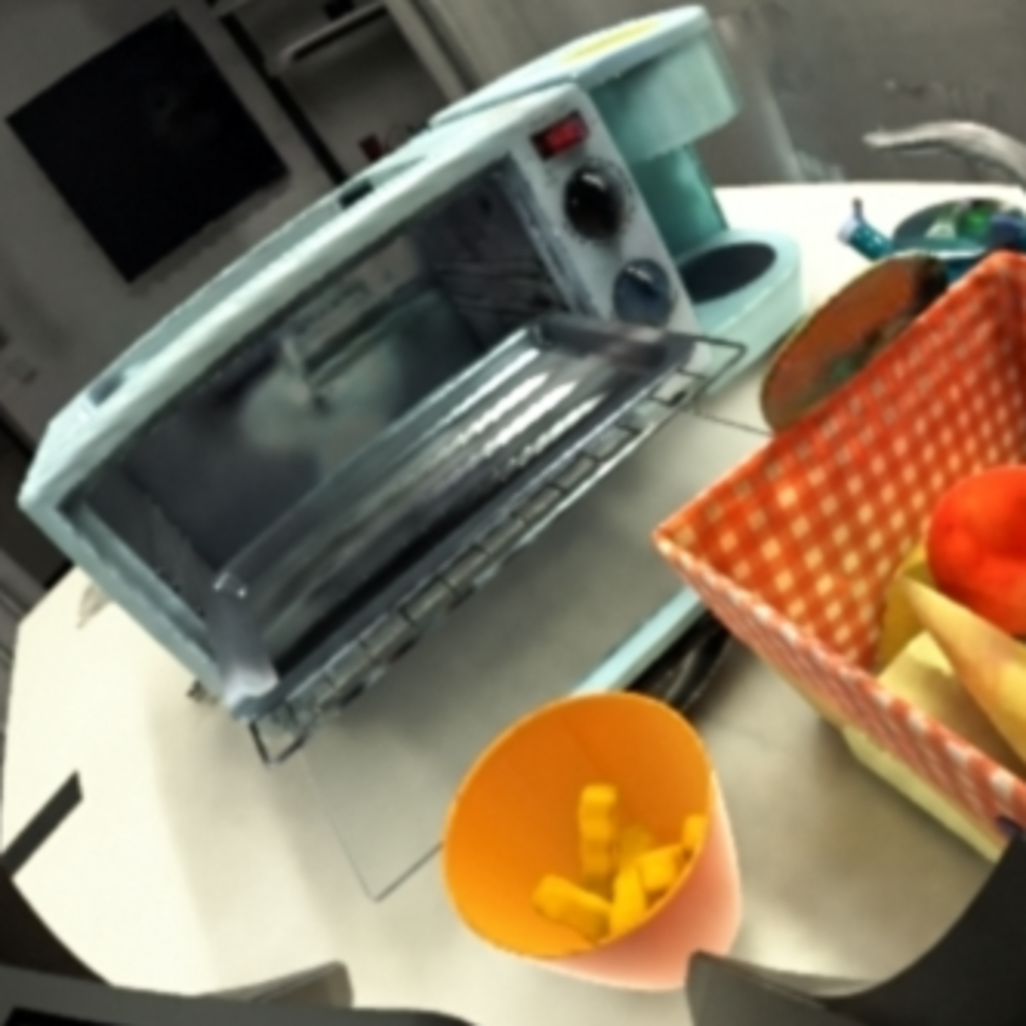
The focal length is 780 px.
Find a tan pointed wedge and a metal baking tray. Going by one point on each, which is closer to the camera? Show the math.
Tan pointed wedge: at (1012, 676), depth ≈ 16.1 cm
Metal baking tray: at (263, 602), depth ≈ 33.5 cm
Depths: 16.1 < 33.5
Answer: tan pointed wedge
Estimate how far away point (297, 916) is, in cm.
32.7
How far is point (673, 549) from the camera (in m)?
0.213
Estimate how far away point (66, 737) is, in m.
0.591
